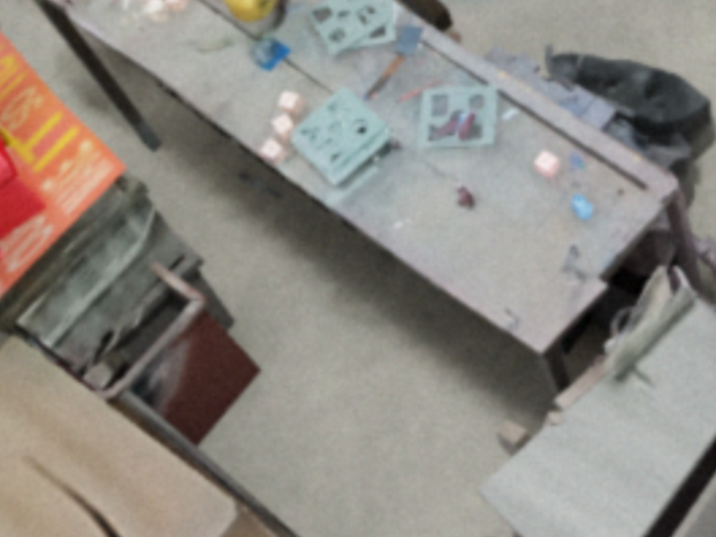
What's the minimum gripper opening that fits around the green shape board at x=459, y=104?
0.14 m.

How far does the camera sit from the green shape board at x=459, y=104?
2.68 m.

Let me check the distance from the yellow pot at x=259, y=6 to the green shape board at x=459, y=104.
0.44 m.

